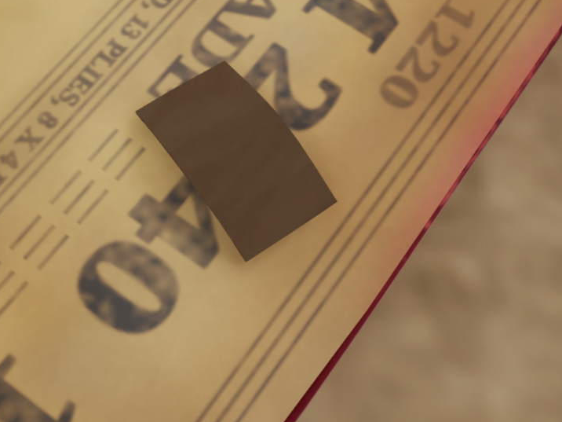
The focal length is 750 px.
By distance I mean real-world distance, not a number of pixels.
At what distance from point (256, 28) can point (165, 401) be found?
13.9 centimetres

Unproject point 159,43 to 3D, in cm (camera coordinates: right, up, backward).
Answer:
(-4.5, 6.1, -28.0)

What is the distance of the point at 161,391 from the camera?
0.767 feet

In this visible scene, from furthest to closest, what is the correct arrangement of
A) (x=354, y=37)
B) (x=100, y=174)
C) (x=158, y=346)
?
(x=354, y=37) > (x=100, y=174) > (x=158, y=346)

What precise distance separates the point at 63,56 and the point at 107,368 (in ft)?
0.379

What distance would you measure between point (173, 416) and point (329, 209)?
0.279ft

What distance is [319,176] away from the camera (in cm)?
25.7

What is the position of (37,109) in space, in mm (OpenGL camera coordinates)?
(-86, 36, -269)

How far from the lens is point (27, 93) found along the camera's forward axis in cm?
27.1

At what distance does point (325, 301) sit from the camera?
24.6 centimetres

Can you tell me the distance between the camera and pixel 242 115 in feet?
0.854

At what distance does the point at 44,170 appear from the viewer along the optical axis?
0.260 m

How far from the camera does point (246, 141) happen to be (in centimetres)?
25.6

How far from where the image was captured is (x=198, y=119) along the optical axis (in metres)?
0.262

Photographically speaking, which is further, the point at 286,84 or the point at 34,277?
the point at 286,84

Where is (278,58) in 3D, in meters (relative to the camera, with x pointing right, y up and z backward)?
(-0.001, 0.056, -0.279)

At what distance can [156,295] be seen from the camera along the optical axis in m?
0.245

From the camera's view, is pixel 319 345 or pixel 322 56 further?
pixel 322 56

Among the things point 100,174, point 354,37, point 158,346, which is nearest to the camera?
point 158,346

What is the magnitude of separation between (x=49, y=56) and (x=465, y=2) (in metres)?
0.157

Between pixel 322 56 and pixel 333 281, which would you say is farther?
pixel 322 56

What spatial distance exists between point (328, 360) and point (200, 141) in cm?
8.5

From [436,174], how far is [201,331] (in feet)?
0.319
